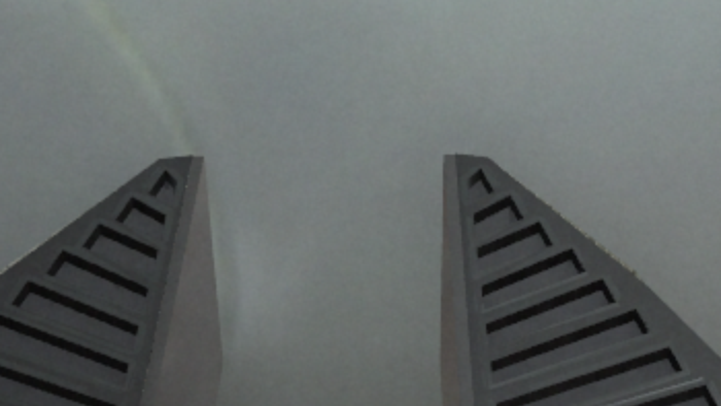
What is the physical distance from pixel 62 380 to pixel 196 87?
0.231 feet

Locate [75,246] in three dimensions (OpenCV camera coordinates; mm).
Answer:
(-26, 4, 138)

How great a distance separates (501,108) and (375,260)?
0.081 feet

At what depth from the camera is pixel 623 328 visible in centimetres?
13.0

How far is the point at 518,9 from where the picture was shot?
190 millimetres

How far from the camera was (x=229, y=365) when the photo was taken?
190 millimetres

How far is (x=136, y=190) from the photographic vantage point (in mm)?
145

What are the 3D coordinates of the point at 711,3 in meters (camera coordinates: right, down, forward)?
(0.044, -0.025, 0.190)

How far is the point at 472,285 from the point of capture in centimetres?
13.3

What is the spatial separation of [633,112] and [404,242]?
33 mm

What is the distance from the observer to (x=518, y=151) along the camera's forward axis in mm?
190

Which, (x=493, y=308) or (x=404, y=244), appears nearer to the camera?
(x=493, y=308)

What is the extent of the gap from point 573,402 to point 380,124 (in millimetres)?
73

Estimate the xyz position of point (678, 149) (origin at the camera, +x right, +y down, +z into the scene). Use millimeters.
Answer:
(40, -7, 191)

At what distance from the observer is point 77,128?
0.619 ft

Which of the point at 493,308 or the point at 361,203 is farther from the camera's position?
the point at 361,203

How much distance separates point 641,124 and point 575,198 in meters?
0.012

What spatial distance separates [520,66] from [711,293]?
0.037m

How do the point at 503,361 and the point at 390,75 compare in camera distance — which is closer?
the point at 503,361

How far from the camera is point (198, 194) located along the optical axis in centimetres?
14.6

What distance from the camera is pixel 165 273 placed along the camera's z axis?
135mm
